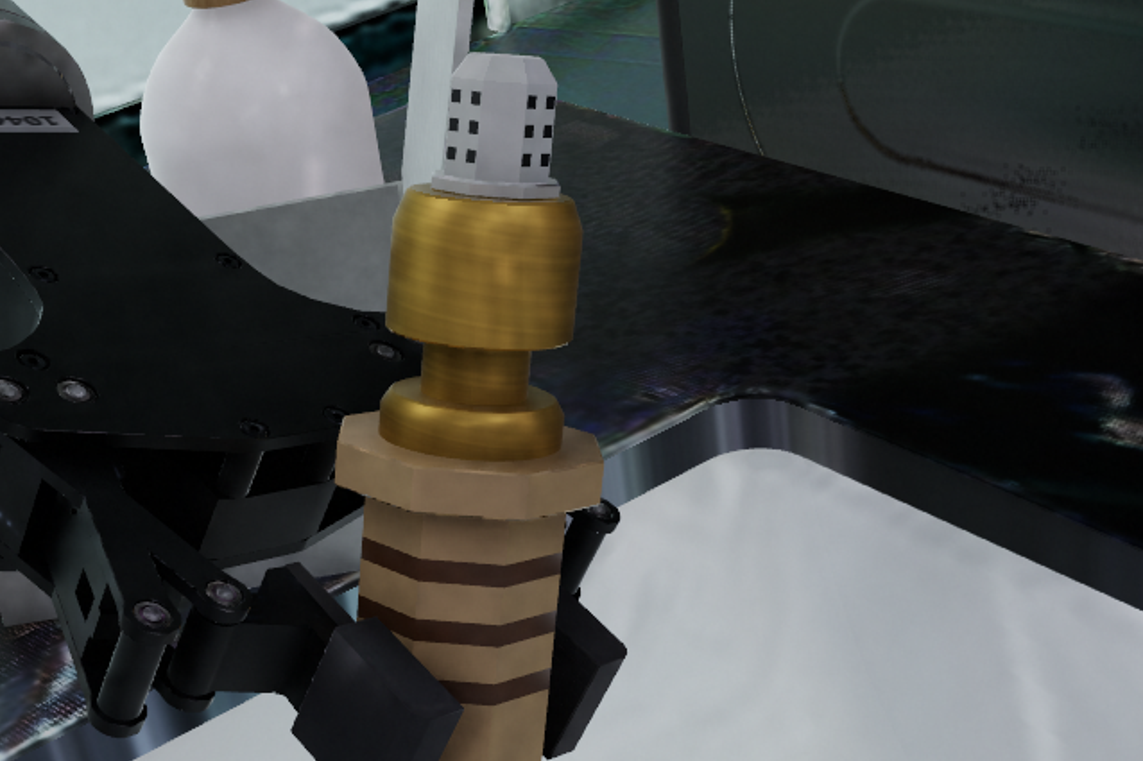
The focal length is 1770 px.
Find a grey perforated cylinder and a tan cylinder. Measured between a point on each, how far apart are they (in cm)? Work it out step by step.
Grey perforated cylinder: pixel (500, 160), depth ≈ 21.7 cm
Tan cylinder: pixel (484, 577), depth ≈ 22.3 cm
Offset in the image plane ≈ 5.1 cm
Depth offset = 22.3 - 21.7 = 0.6 cm
Distance = sqrt(offset in the image plane^2 + depth offset^2) = sqrt(5.1^2 + 0.6^2) = 5.1 cm
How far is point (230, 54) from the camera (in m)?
0.557
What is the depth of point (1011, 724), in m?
0.419
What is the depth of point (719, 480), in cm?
46.4
